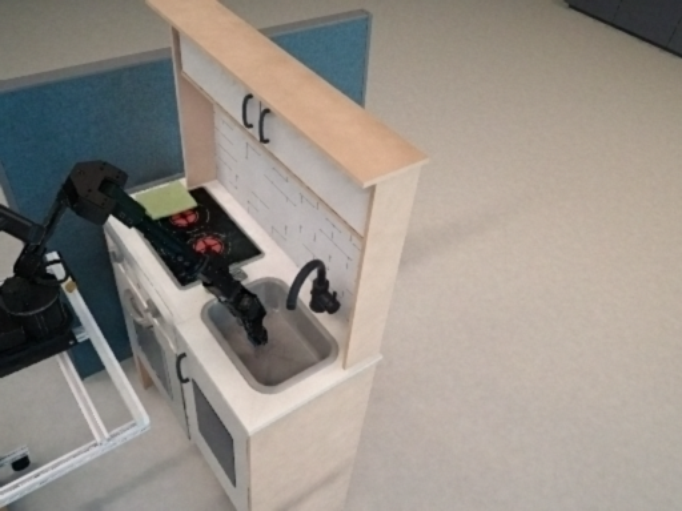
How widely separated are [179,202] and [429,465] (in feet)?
3.27

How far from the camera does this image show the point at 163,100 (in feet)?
4.64

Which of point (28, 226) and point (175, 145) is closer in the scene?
point (28, 226)

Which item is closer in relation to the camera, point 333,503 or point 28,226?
point 28,226

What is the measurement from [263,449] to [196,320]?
0.26 metres

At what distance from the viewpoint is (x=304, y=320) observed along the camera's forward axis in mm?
1134

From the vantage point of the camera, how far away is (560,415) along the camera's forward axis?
1.82 m

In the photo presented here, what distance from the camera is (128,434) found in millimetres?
965

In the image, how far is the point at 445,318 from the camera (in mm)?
2065

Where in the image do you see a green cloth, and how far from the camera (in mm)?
(169, 204), 1307 mm

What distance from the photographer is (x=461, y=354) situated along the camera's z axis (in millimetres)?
1956

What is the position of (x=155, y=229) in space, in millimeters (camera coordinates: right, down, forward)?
(-286, -40, 907)

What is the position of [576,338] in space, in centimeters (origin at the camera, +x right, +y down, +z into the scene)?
(82.1, 29.1, 205.6)

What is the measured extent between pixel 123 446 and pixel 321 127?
3.971 feet

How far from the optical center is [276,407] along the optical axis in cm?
97.5

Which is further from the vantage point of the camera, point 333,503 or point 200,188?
point 333,503

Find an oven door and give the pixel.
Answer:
(145, 342)

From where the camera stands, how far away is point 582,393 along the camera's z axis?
6.199ft
